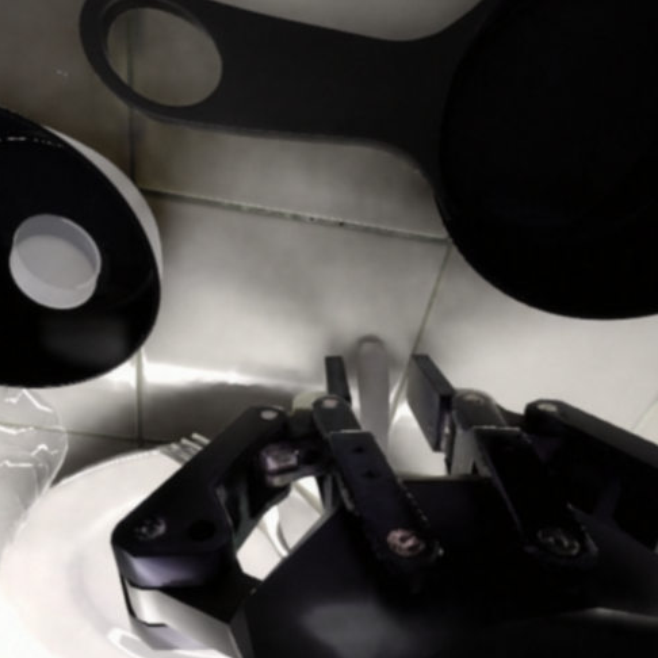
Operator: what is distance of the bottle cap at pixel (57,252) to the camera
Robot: about 138 millimeters
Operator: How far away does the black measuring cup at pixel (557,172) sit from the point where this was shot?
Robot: about 134 millimeters
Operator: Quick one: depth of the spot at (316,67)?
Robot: about 91 millimeters
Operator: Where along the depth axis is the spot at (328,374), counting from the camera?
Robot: about 152 millimeters
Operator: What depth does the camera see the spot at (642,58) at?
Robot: about 123 millimeters
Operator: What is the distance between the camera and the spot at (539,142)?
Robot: about 130 millimeters
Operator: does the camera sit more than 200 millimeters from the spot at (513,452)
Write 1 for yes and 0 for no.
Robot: 0
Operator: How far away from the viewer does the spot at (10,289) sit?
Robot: about 149 millimeters
